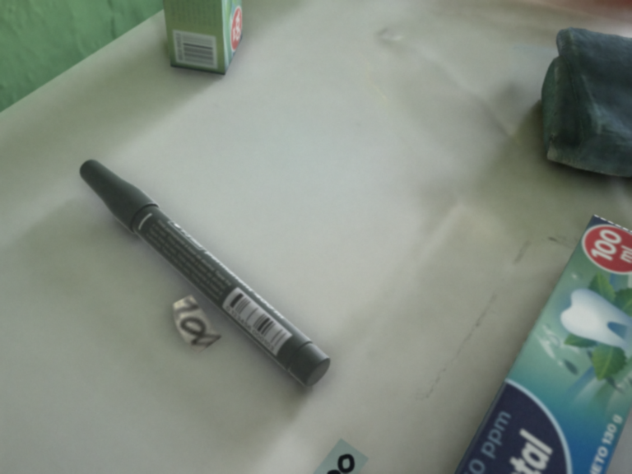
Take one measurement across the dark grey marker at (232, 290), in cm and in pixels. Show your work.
Physical size: about 1.5 cm
Opposite edges: (218, 308), (242, 280)
Size in the image = sqrt((242 - 218)^2 + (308 - 280)^2) = 37 px
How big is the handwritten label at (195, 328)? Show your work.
Physical size: about 2.3 cm
Opposite edges: (176, 302), (208, 346)
Size in the image = sqrt((208 - 176)^2 + (346 - 302)^2) = 54 px
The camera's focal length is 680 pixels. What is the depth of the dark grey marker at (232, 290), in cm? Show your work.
Distance = focal length * physical size / size in the image = 680 * 1.5 / 37 = 27.6 cm
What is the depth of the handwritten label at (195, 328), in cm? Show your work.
Distance = focal length * physical size / size in the image = 680 * 2.3 / 54 = 29.0 cm
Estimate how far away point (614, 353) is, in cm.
24.0
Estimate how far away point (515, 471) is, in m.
0.210
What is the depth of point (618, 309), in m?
0.252
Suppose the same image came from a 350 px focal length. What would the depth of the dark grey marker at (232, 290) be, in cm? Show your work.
Distance = focal length * physical size / size in the image = 350 * 1.5 / 37 = 14.2 cm
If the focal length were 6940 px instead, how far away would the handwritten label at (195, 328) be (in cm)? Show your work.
Distance = focal length * physical size / size in the image = 6940 * 2.3 / 54 = 295.6 cm
